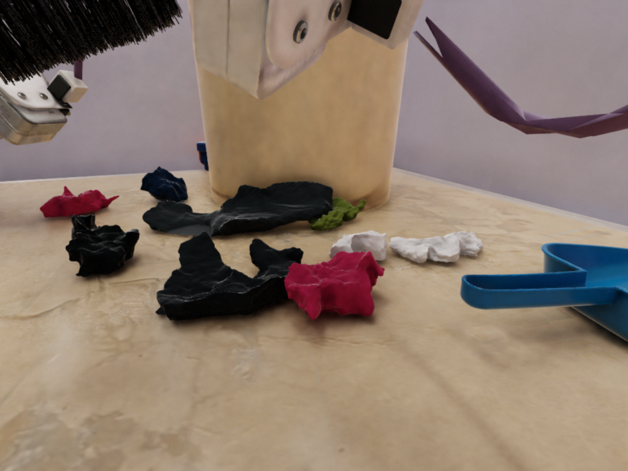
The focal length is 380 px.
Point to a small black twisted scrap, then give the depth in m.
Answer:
[94,251], 0.239 m

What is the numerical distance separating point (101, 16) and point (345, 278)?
16.7 centimetres

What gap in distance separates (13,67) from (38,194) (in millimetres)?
359

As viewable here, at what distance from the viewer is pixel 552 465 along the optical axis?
4.68 inches

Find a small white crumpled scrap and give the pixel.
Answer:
(419, 249)

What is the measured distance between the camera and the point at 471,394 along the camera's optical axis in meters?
0.147

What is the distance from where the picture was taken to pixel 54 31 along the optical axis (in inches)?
6.31

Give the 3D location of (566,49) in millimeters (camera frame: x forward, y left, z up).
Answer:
(401, -264, 194)

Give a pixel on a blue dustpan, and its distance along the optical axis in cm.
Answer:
(605, 294), 17.5 cm

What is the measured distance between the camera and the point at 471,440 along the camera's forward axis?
0.419 feet

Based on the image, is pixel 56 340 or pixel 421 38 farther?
pixel 56 340

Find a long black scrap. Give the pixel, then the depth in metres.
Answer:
(179, 220), 0.333 metres

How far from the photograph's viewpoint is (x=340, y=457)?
121 mm

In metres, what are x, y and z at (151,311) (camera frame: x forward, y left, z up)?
(0.202, 0.086, -0.040)

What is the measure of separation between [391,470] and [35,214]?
1.300 feet

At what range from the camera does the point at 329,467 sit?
0.386 feet

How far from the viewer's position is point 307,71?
31.9 cm

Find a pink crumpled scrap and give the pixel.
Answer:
[324, 287]

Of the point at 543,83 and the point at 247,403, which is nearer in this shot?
the point at 247,403

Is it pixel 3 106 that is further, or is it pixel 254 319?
pixel 3 106

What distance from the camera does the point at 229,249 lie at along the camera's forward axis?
28.7 centimetres

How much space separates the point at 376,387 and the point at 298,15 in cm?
13.0
